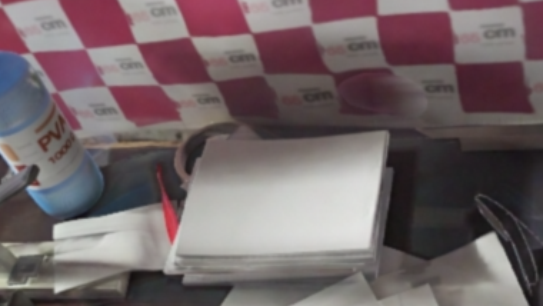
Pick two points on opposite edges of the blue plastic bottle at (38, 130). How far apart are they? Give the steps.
True size ~ 7.4 cm
Opposite edges: (2, 155), (62, 115)
Size in pixels = sqrt((62 - 2)**2 + (155 - 115)**2) = 72 px
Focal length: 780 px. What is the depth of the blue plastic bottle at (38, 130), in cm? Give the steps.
Depth = focal length * true size / size in pixels = 780 * 7.4 / 72 = 80.2 cm
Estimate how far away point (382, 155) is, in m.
0.760
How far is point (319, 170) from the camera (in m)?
0.773
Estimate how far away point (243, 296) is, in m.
0.765
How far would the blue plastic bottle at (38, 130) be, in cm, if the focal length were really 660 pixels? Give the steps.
Depth = focal length * true size / size in pixels = 660 * 7.4 / 72 = 67.8 cm
